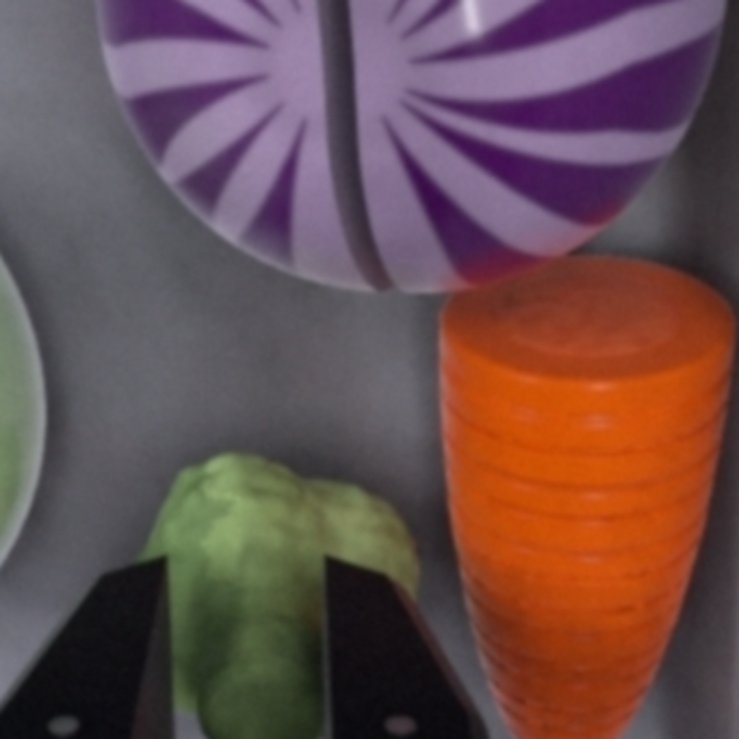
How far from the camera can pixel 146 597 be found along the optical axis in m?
0.152

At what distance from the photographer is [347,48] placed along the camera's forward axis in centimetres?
13.4

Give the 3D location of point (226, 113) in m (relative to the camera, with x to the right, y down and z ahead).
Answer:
(-0.012, -0.022, 0.131)

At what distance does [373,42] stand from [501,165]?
1.5 cm

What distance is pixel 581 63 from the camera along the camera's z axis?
12.6 cm

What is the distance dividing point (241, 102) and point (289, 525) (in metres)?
0.057

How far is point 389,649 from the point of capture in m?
0.142

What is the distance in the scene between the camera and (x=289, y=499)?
0.562 feet

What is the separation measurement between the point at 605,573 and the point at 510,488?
0.014 m

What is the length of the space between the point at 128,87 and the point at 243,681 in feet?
0.199

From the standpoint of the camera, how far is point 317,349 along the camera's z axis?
0.190m

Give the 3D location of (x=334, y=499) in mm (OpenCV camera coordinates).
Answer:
(-4, 15, 177)

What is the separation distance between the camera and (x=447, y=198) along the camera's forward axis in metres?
0.131

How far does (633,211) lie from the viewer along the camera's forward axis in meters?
0.179

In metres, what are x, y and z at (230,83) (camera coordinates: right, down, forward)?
(-0.012, -0.024, 0.130)

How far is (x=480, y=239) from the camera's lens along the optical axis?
0.446 ft
